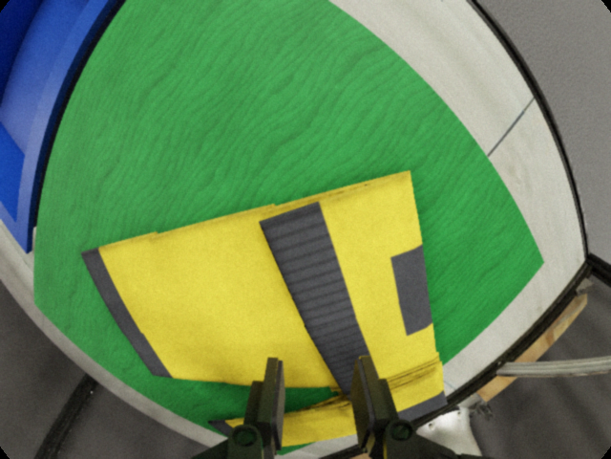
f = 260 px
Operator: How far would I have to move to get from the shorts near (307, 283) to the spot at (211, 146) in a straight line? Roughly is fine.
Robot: about 0.09m
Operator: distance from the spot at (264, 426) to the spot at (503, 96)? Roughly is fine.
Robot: about 0.30m
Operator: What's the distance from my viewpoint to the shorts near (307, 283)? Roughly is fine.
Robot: about 0.14m
